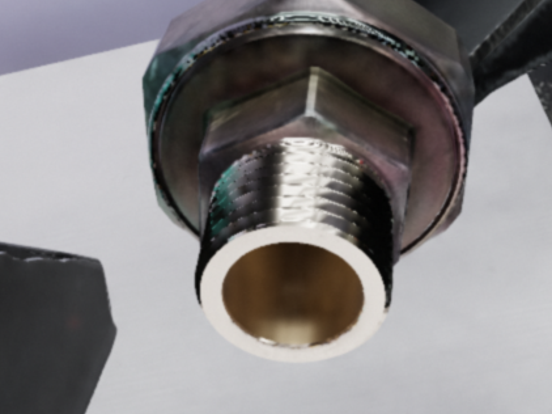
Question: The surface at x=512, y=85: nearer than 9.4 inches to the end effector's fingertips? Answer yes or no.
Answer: No

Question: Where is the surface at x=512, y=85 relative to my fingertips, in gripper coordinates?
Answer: 2.9 inches to the right, 6.7 inches down, 14.9 inches forward

